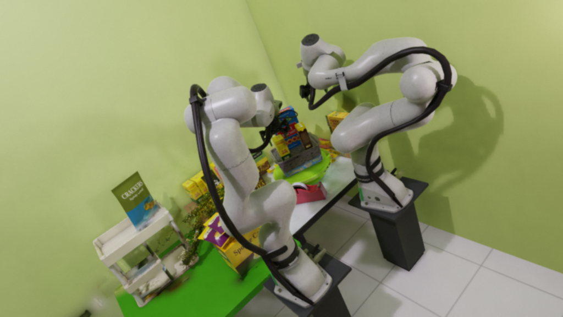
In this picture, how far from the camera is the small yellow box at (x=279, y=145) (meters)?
About 1.64 m.

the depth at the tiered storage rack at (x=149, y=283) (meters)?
About 1.58 m.

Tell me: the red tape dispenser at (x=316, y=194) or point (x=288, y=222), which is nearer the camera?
Point (x=288, y=222).

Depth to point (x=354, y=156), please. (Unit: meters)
About 1.33 m.

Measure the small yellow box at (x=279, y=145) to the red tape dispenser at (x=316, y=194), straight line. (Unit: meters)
About 0.29 m.

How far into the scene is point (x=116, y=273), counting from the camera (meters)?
About 1.40 m.

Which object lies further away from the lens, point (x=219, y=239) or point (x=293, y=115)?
Point (x=293, y=115).

